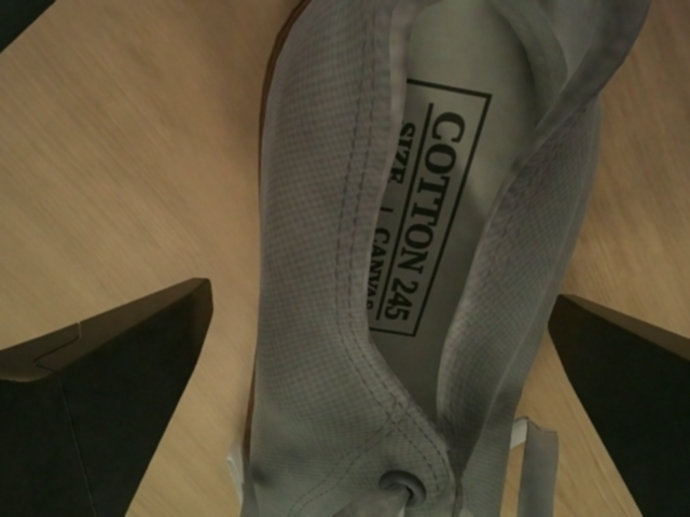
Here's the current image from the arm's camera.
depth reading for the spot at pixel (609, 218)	5 inches
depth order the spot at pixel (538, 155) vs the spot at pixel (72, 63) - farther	The spot at pixel (72, 63)
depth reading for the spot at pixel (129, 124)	5 inches
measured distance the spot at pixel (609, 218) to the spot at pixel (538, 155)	4 inches
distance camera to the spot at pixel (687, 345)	3 inches
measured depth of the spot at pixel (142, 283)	6 inches
